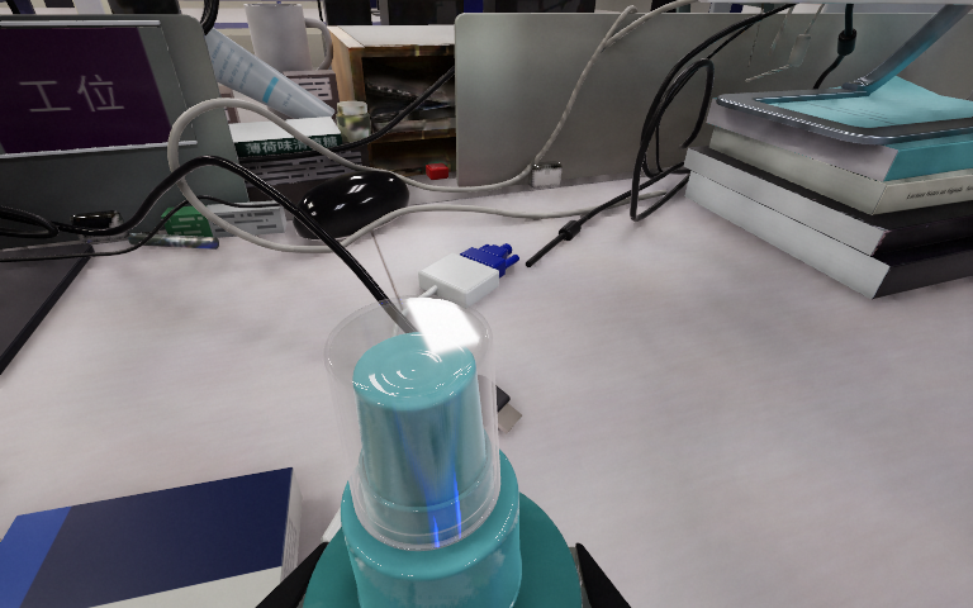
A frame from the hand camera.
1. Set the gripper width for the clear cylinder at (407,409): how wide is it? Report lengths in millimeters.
18 millimeters
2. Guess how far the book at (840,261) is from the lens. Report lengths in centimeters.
37.0 centimeters
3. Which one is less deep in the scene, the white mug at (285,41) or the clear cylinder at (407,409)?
the clear cylinder
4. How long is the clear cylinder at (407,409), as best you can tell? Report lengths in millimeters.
31 millimeters
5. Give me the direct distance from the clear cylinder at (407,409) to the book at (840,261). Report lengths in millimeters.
429 millimeters
